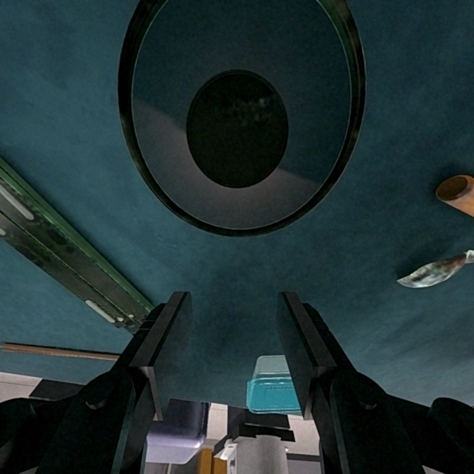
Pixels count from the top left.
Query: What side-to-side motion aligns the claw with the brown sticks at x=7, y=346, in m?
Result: Left: 0.355 metres
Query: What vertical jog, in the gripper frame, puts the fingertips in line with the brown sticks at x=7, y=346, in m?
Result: Down: 0.186 metres
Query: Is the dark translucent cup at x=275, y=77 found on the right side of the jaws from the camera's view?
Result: Yes
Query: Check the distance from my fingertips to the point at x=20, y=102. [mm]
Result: 220 millimetres
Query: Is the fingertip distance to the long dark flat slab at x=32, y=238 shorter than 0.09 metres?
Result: No
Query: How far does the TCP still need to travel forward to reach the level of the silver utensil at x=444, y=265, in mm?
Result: 94 millimetres
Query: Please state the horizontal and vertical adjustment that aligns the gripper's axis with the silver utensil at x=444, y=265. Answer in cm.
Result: Right: 20.9 centimetres, down: 2.2 centimetres
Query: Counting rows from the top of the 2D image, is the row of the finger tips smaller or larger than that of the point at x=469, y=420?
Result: Smaller
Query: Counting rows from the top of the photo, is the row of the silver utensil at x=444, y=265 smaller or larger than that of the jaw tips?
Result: Smaller
